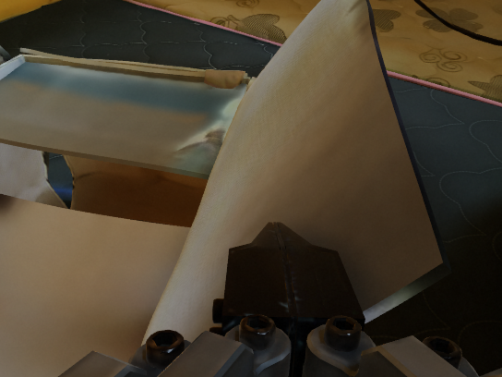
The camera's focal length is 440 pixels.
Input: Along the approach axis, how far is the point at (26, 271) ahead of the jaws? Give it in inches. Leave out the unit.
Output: 3.4
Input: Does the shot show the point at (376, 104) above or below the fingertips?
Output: above
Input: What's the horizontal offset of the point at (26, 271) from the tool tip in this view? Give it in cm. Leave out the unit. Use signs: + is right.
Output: -12.8
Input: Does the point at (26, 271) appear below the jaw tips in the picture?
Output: yes
